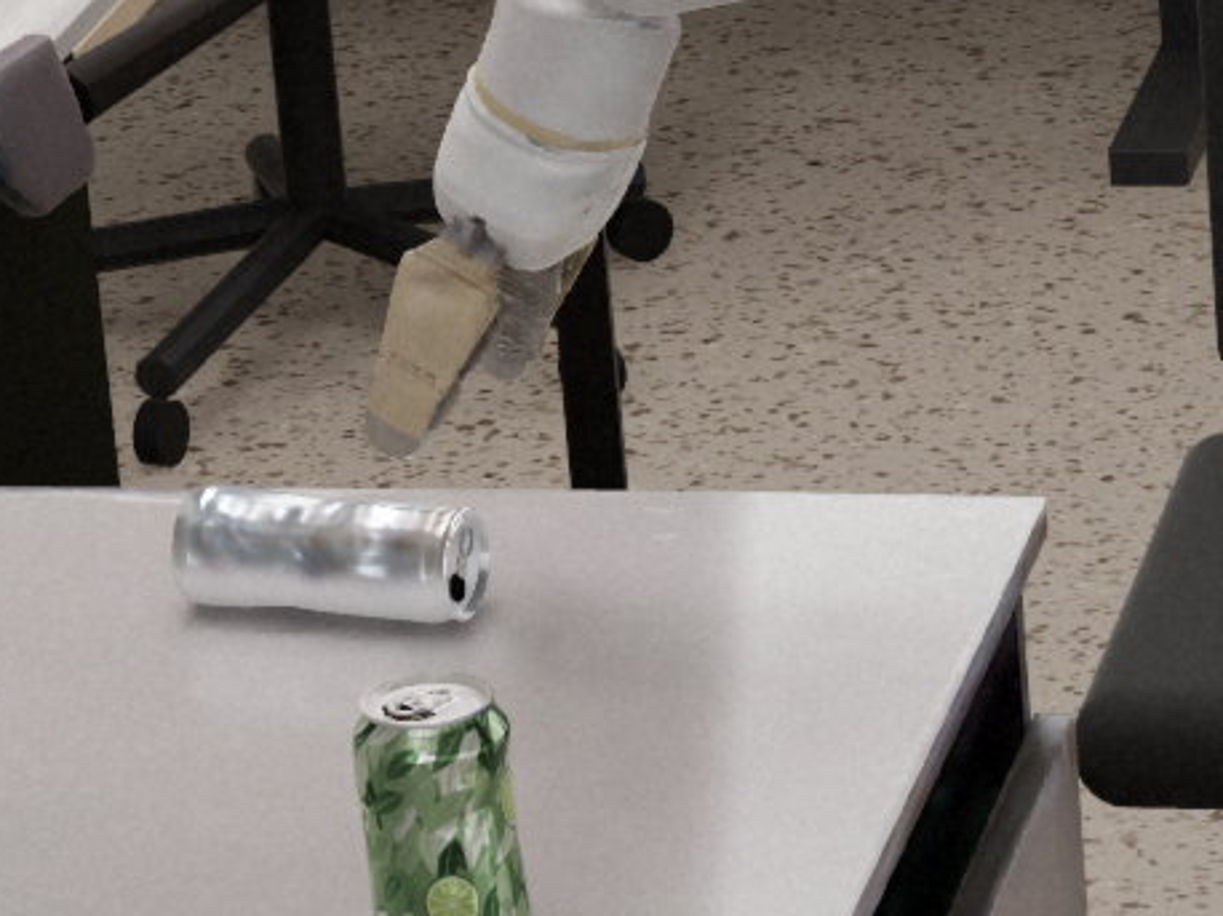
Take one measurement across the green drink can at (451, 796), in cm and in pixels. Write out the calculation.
Actual size: about 6.0 cm
Edge pixels: (360, 807), (512, 789)
Size in pixels = sqrt((512 - 360)^2 + (807 - 789)^2) = 153 px
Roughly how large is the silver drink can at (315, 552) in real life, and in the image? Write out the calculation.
Actual size: about 14.2 cm
Edge pixels: (173, 541), (488, 566)
Size in pixels = sqrt((488 - 173)^2 + (566 - 541)^2) = 316 px
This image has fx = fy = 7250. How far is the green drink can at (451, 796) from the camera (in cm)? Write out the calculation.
Depth = focal length * actual size / size in pixels = 7250 * 6.0 / 153 = 284.3 cm
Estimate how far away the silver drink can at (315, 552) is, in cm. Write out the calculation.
Depth = focal length * actual size / size in pixels = 7250 * 14.2 / 316 = 325.8 cm
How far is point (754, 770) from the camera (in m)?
3.044
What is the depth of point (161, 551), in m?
3.361
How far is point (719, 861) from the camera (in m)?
2.958
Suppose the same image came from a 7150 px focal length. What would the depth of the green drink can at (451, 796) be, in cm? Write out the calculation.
Depth = focal length * actual size / size in pixels = 7150 * 6.0 / 153 = 280.4 cm
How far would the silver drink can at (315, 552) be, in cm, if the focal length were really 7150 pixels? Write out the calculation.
Depth = focal length * actual size / size in pixels = 7150 * 14.2 / 316 = 321.3 cm
